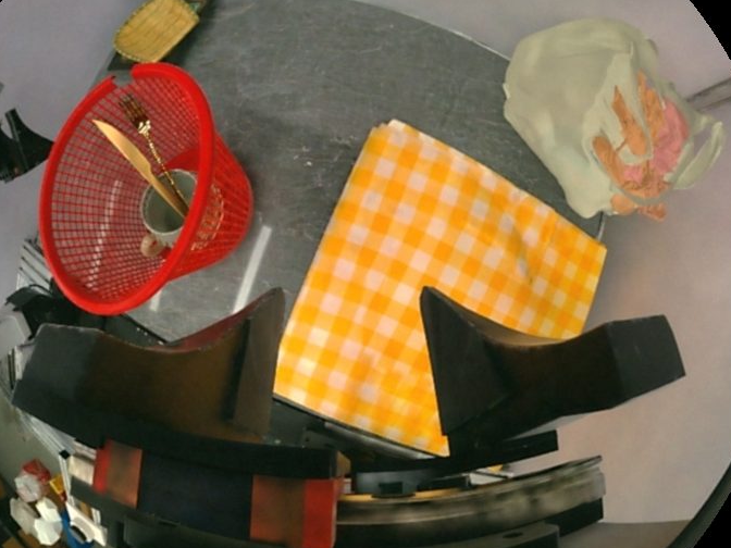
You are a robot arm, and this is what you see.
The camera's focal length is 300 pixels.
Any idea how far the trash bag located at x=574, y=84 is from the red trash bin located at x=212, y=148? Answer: ~40.5 centimeters.
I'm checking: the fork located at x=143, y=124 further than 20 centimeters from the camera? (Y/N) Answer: Y.
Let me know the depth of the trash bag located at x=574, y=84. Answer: ~26.0 centimeters.
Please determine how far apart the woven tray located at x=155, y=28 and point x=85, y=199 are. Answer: ~38.8 centimeters.
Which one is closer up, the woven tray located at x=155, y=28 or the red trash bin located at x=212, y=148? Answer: The red trash bin.
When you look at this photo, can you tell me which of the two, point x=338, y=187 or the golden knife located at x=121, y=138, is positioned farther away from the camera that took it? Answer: Point x=338, y=187.
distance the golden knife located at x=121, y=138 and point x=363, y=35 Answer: ~41.4 centimeters.
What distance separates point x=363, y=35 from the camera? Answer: ~41.1 centimeters.
